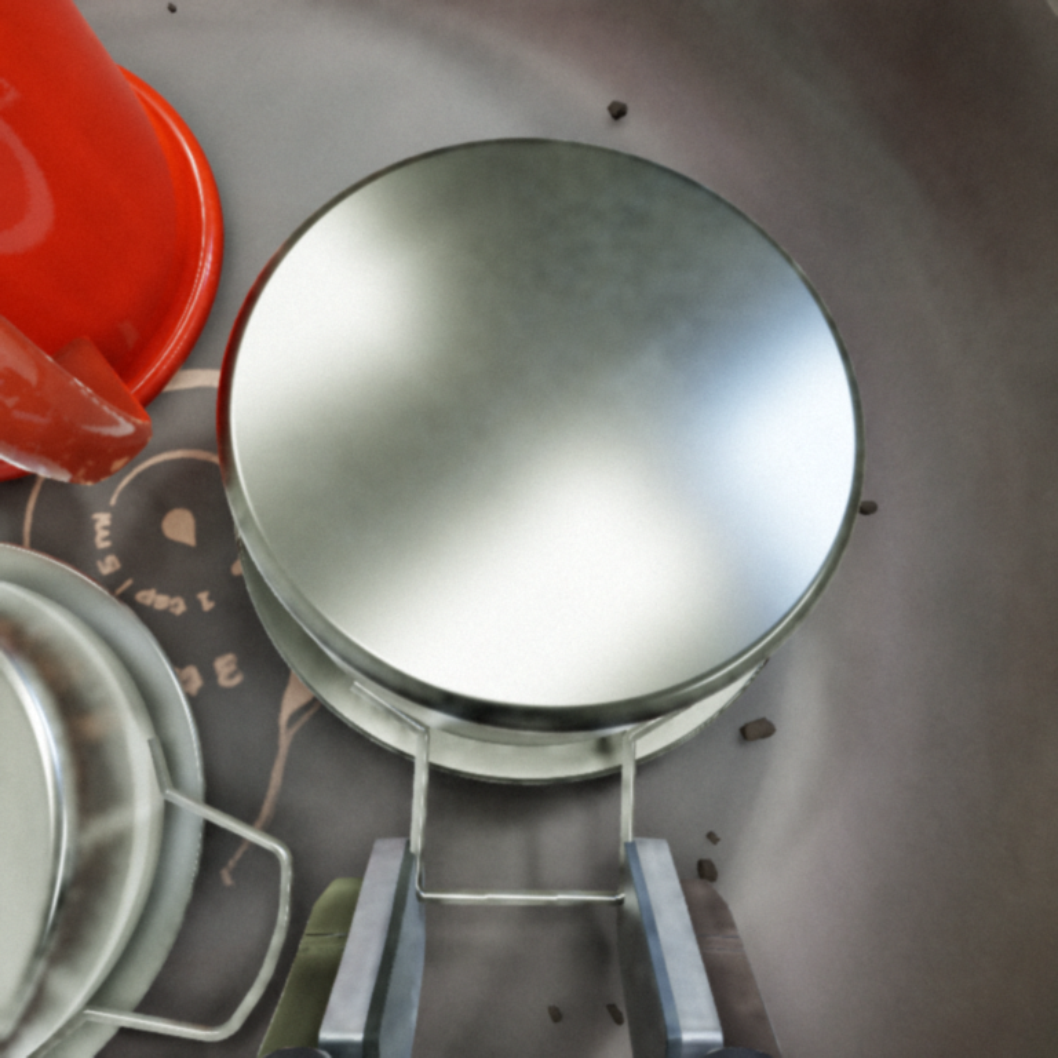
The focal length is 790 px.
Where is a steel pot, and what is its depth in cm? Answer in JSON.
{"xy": [473, 566], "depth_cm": 9.6}
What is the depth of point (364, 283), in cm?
10.7
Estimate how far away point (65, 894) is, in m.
0.105
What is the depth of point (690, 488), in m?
0.101
